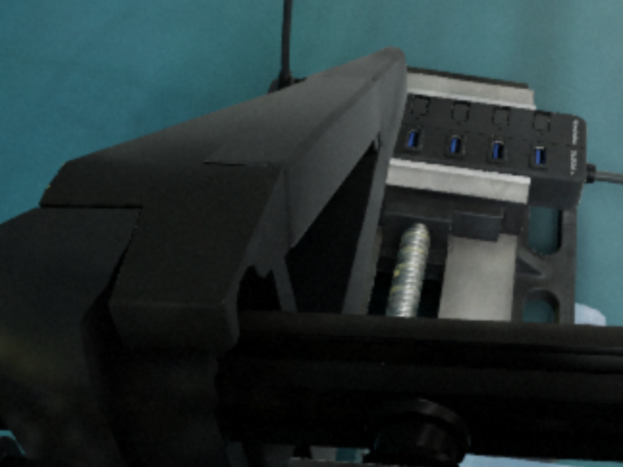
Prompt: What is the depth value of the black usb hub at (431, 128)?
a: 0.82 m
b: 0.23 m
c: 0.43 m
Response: c

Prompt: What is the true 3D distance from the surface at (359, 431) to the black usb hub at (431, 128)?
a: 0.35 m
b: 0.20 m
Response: a

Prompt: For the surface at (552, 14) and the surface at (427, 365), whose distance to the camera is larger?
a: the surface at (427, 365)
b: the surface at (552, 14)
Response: b

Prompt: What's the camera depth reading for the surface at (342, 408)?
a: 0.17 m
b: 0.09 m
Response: b

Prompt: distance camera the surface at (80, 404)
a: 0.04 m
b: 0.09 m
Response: b

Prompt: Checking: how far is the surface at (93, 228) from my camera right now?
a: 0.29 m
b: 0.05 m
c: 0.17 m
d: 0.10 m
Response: d

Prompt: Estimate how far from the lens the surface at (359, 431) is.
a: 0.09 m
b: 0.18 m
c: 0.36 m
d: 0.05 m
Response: a

